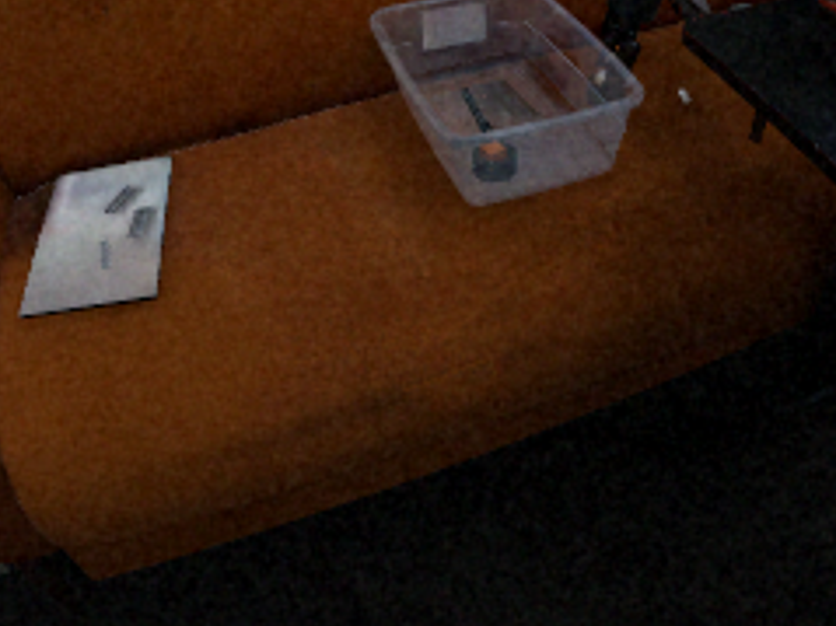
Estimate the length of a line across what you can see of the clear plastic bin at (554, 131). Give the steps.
Physical size: about 27.0 cm
Edges: (419, 125), (597, 41)
Size in the image = sqrt((597 - 419)^2 + (125 - 41)^2) = 197 px
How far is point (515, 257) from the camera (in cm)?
103.5
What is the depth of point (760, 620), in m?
1.09
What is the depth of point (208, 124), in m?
1.25
